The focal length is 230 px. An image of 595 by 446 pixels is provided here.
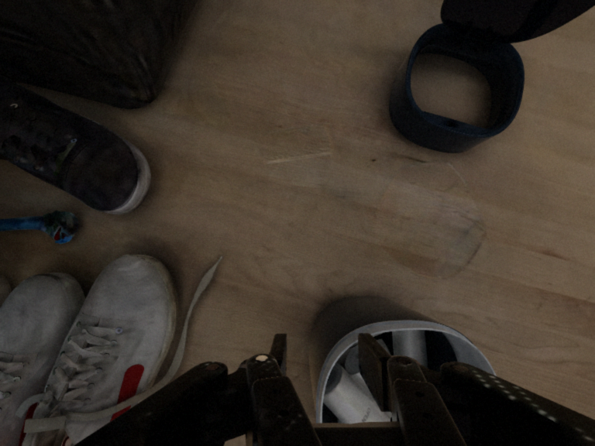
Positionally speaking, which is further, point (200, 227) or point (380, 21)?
point (380, 21)

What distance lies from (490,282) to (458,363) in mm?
251

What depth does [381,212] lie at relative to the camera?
0.928 ft

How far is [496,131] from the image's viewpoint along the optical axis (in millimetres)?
252

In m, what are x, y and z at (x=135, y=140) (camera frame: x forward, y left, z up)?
(0.282, 0.196, 0.100)

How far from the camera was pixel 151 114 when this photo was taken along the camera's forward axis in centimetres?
28.6

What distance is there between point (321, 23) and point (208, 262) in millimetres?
338

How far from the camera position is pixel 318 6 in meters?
0.309

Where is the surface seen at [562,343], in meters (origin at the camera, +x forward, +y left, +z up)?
(0.274, -0.310, -0.141)

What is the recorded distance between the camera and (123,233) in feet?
0.886

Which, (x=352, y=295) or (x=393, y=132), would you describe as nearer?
(x=352, y=295)

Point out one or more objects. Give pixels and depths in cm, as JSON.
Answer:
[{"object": "dark shoe", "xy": [70, 156], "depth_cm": 22.9}, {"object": "white ring", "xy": [466, 355], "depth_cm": 18.9}, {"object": "dark blue container lid", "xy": [478, 30], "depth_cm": 25.6}, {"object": "dark round container", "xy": [340, 310], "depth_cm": 23.1}]

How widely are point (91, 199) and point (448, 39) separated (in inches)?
17.16

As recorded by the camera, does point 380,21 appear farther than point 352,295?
Yes

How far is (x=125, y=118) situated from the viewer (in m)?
0.284

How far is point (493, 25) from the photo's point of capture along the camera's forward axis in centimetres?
24.4

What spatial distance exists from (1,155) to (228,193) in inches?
7.99

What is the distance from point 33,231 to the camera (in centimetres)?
26.7
